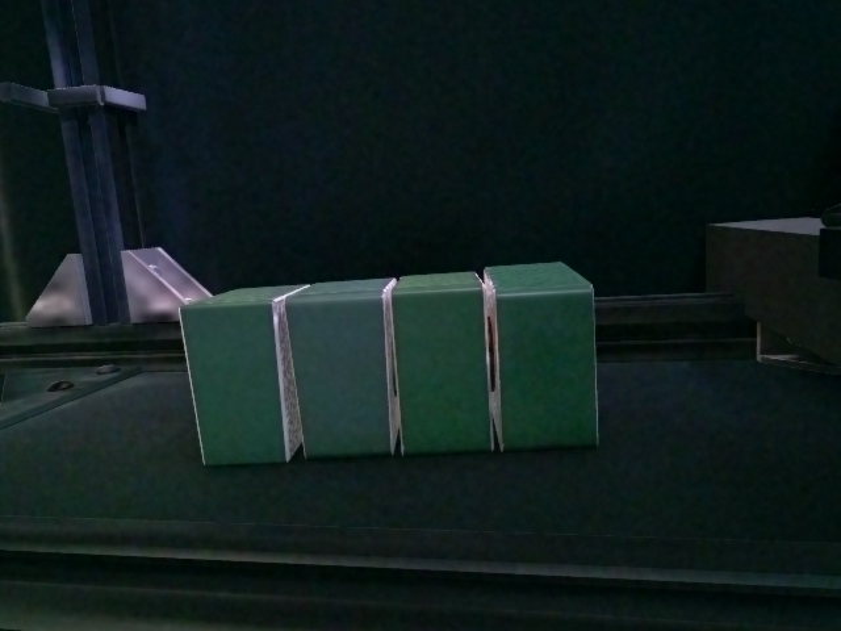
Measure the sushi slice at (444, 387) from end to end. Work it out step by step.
Physical size ~ 4.2 cm
Opposite edges: (436, 273), (449, 454)
Size in pixels = sqrt((449 - 436)**2 + (454 - 273)**2) = 181 px
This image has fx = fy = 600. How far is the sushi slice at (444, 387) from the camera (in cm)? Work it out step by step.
Distance from the camera = focal length * physical size / size in pixels = 600 * 4.2 / 181 = 13.9 cm
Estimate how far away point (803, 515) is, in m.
0.099
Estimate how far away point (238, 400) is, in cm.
13.4
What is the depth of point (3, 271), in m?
0.331
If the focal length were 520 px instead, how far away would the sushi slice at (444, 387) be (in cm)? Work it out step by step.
Distance from the camera = focal length * physical size / size in pixels = 520 * 4.2 / 181 = 12.1 cm
